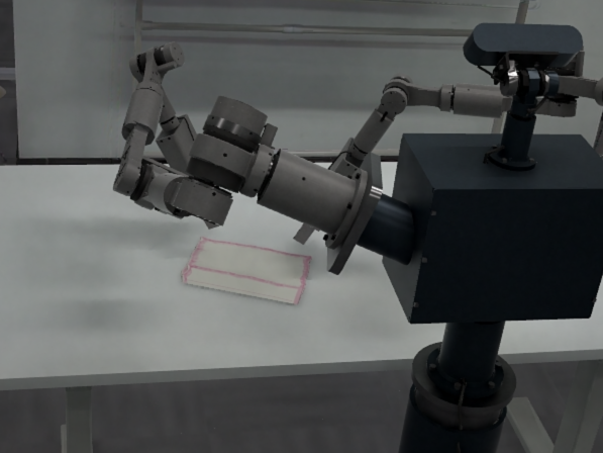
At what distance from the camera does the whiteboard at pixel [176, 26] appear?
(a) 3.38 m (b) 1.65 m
(a)
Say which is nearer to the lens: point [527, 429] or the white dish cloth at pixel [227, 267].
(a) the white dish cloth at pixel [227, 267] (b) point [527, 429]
(a)
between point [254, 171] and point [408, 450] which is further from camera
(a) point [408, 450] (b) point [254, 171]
(a)
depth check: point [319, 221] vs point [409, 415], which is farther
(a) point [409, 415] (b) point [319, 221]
(a)
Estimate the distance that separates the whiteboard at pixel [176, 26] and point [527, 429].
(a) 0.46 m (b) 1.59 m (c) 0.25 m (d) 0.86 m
(b)
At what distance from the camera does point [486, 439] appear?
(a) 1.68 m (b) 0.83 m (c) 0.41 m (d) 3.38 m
(a)
